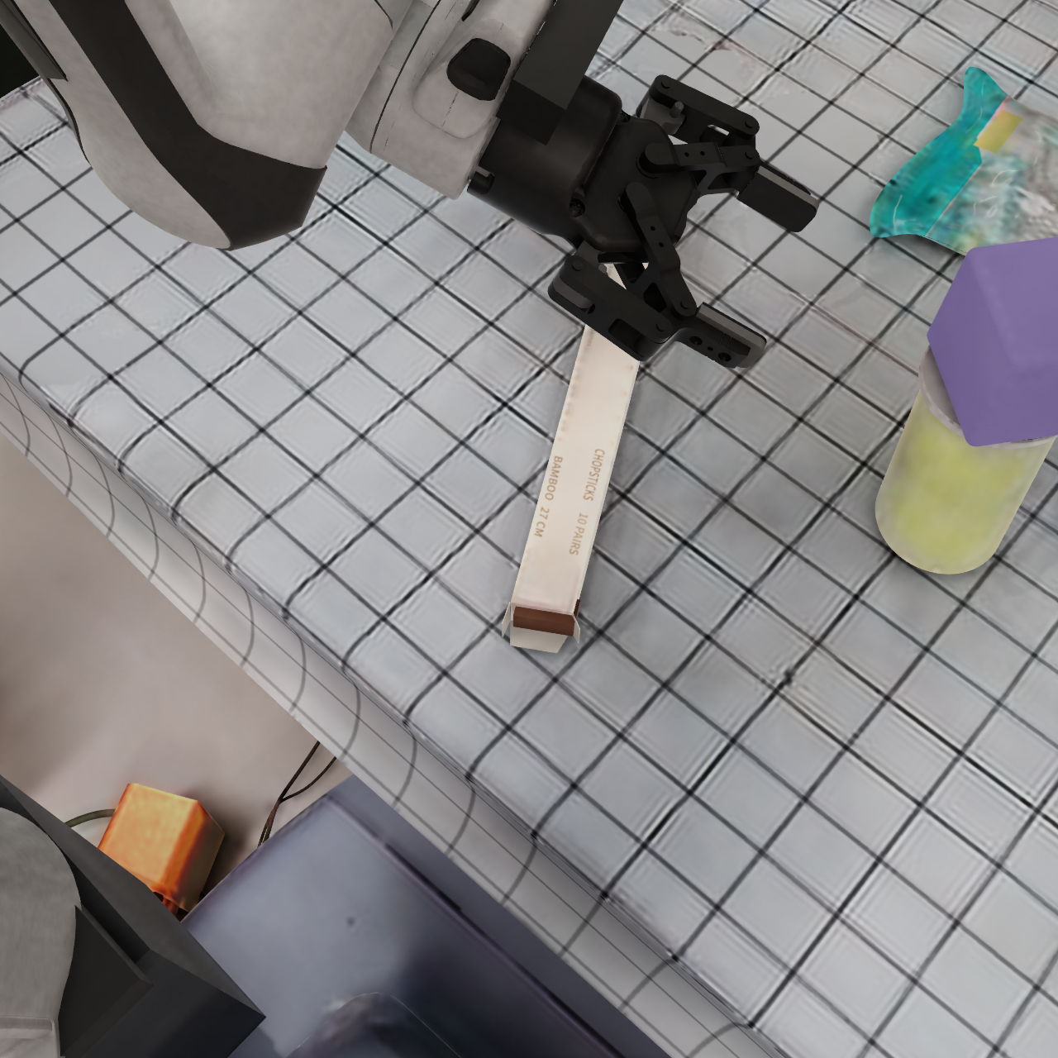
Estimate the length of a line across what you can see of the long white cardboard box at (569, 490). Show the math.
Physical span ≈ 3.7 cm
Endpoints: (542, 483), (604, 500)
Span in pixels = √((604 - 542)² + (500 - 483)²) = 64 px
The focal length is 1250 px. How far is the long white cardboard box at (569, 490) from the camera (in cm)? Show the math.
Distance from the camera = focal length · physical span / span in pixels = 1250 · 3.7 / 64 = 72.3 cm
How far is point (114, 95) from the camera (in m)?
0.409
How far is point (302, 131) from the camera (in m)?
0.480
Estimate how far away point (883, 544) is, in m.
0.735
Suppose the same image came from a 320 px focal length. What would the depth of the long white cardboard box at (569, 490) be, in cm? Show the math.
Distance from the camera = focal length · physical span / span in pixels = 320 · 3.7 / 64 = 18.5 cm
